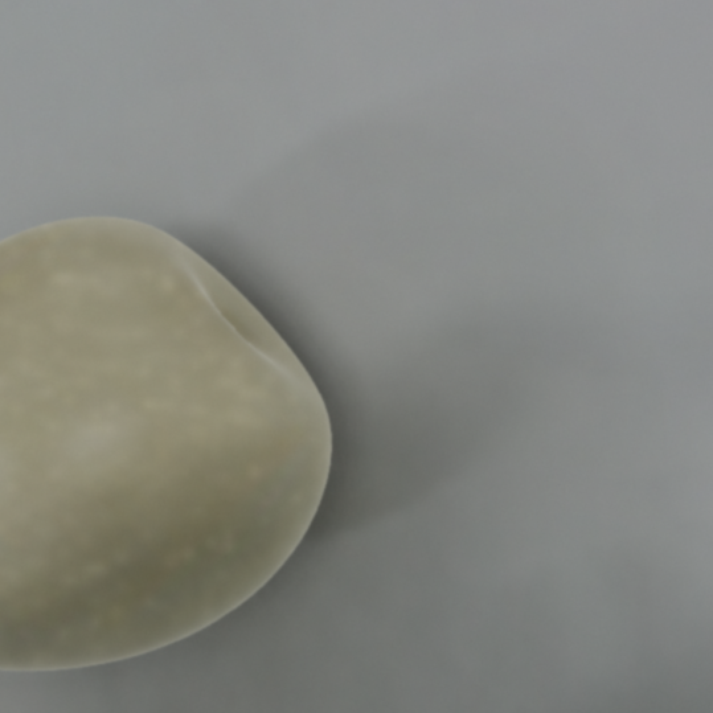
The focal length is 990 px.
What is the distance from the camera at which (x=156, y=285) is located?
150mm

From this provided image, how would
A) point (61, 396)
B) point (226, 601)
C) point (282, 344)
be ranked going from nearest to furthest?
point (61, 396) → point (226, 601) → point (282, 344)

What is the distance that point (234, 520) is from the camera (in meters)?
0.150

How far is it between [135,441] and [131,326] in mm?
17

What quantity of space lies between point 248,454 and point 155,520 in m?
0.017

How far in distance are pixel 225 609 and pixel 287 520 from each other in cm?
1.9

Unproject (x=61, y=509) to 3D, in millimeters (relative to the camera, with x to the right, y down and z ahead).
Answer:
(-42, 22, 140)

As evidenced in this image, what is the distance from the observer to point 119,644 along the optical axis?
0.514 ft

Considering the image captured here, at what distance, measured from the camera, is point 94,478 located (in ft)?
0.457

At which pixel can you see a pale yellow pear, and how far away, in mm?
(52, 427), 139 mm

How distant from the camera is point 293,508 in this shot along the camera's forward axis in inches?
6.28

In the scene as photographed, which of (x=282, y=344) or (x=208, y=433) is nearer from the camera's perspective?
(x=208, y=433)

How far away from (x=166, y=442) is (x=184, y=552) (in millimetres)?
18

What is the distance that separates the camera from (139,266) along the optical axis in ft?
0.499

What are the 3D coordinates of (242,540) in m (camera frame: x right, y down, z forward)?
(-0.018, 0.028, 0.152)

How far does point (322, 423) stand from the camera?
0.169 meters

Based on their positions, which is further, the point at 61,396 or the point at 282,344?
the point at 282,344

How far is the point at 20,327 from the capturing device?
0.143 m
